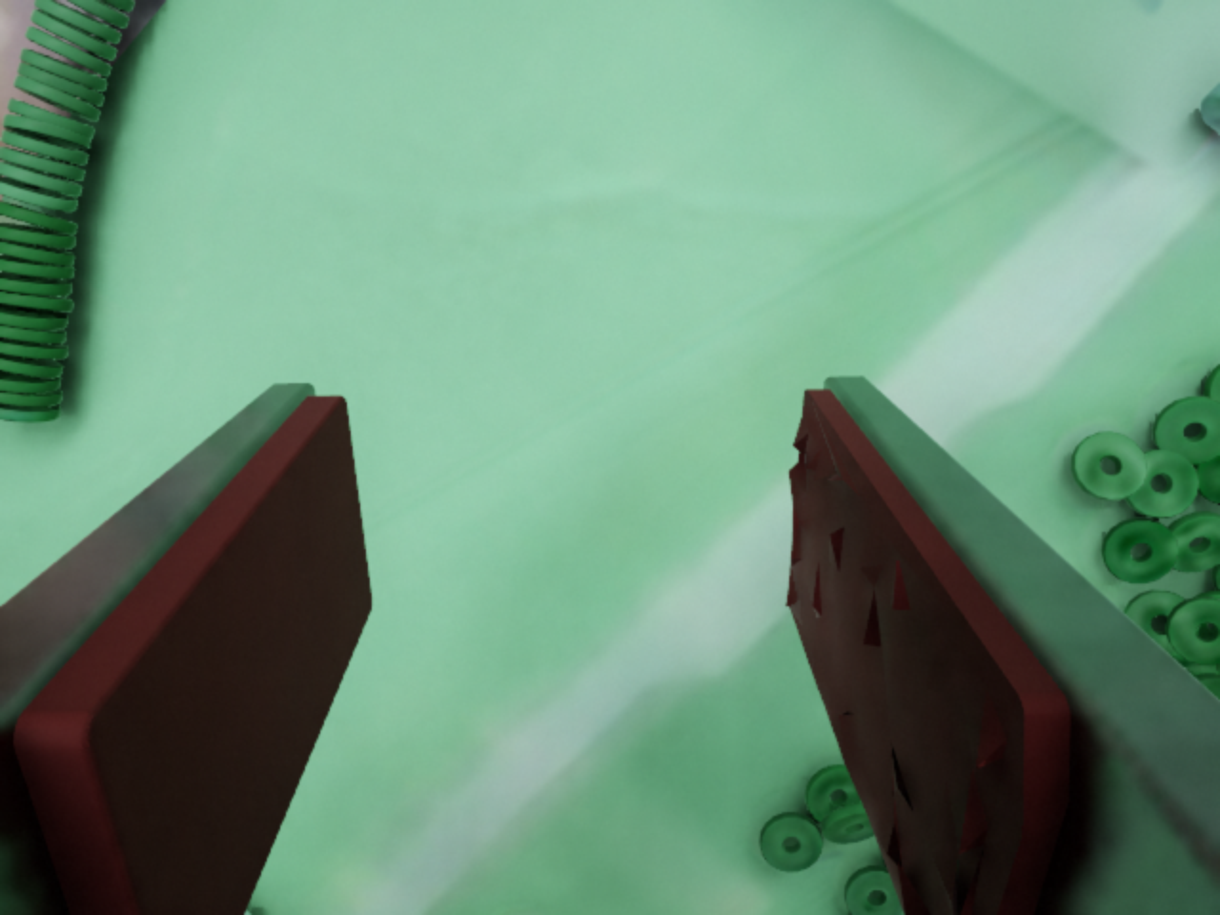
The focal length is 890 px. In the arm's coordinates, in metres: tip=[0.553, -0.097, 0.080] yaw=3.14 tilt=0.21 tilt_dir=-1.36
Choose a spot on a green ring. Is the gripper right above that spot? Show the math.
Green ring: at (769, 851)
Spot straight below the gripper: (598, 412)
Offset right in the image ~ 0.027 m
Offset up in the image ~ -0.072 m
Image right, in the arm's axes = (cos(yaw), sin(yaw)) = (cos(3.14), sin(3.14)) = (-1.000, 0.002)
Image up, in the arm's axes = (-sin(yaw), cos(yaw)) = (-0.002, -1.000)
Move = offset right * image right + offset up * image up = 0.027 * (-1.000, 0.002) + (-0.072) * (-0.002, -1.000) = (-0.027, 0.072) m
Goal = tip + move = (0.553, -0.097) + (-0.027, 0.072) = (0.526, -0.025) m
Distance to move = sqrt((-0.027)**2 + 0.072**2) = 0.077 m
Lined up (within 0.02 m)? 0.077 >= 0.02, so no
